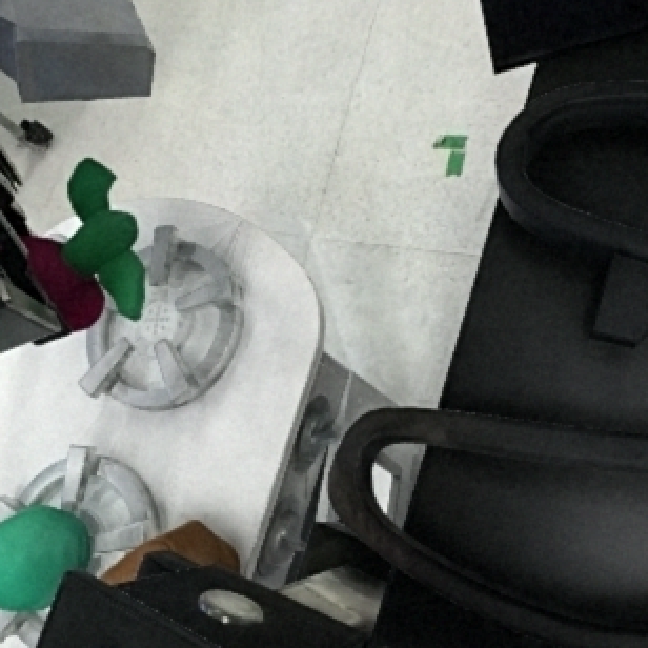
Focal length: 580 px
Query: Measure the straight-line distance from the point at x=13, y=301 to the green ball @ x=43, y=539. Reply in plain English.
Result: I get 19.3 centimeters.
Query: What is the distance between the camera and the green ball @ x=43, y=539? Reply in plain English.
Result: The depth is 34.8 centimeters.
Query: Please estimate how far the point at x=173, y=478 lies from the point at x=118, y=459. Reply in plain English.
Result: I'd say 5.0 centimeters.
